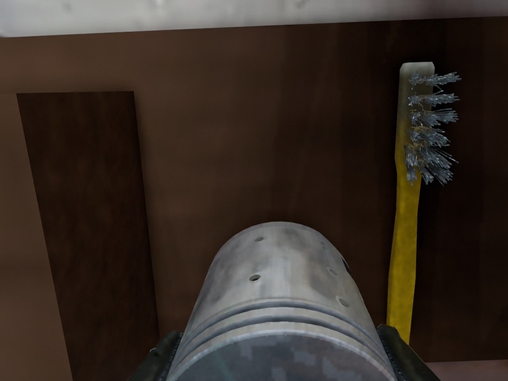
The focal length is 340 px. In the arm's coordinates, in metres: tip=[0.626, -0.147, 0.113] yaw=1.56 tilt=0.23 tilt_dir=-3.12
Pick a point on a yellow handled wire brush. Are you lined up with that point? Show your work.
Yellow handled wire brush: at (401, 264)
Where the gripper would land: (278, 246)
Offset right in the picture ≈ 0.053 m
Offset up in the picture ≈ -0.007 m
Picture right, in the arm's axes = (cos(yaw), sin(yaw)) = (cos(1.56), sin(1.56)) = (0.011, 1.000)
Picture up, in the arm's axes = (-sin(yaw), cos(yaw)) = (-1.000, 0.011)
Move = offset right × picture right + offset up × picture up = 0.053 × (0.011, 1.000) + (-0.007) × (-1.000, 0.011) = (0.008, 0.053) m
New position = tip + move = (0.626, -0.147) + (0.008, 0.053) = (0.634, -0.094) m
Distance to move = √(0.008² + 0.053²) = 0.054 m
Lined up (within 0.02 m)? 0.054 ≥ 0.02, so no
